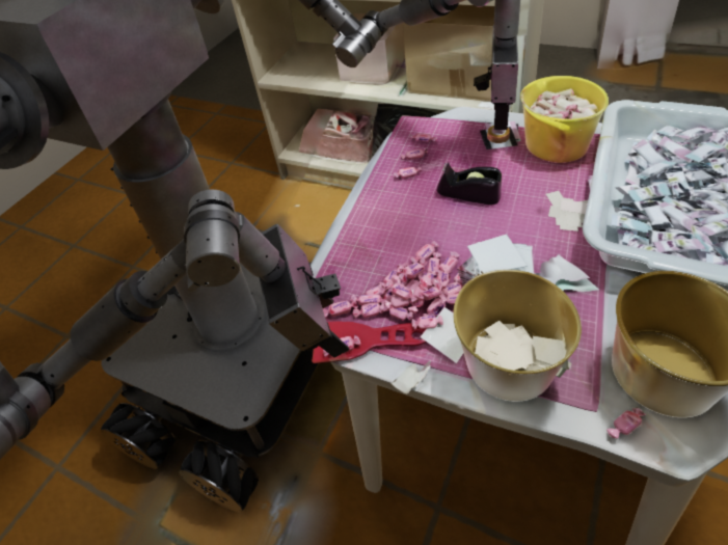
How far does the black tape dispenser seen at [469, 180] lie from the point of view of this shot? A rough figure will do. Tell me briefly.
About 1.0 metres from the camera.

how far away is the pink bag seen at [347, 128] from the camera in this shot
A rough figure will do. Answer in a sentence.
The depth is 2.1 metres.

quick check: the yellow bucket seen at [566, 136] or pixel [493, 323] closer to cam? Answer in a sentence.
Pixel [493, 323] is closer to the camera.

For this image, determine the depth of the golden bucket seen at [666, 312]. A rough figure will do. Tell me briefly.
0.8 metres.

what is distance between the black tape dispenser seen at [469, 180] and the yellow bucket seen at [566, 136]
A rough figure will do. Answer in a sentence.
That's roughly 0.2 metres.

Depth reading at the red utensil seen at [374, 341]? A rough figure will do. Answer in a sentence.
It's 0.9 metres away.

Work out how far pixel [194, 389] is from the camera's viewpoint. A rough figure will do. Answer in a sentence.
It's 1.4 metres away.

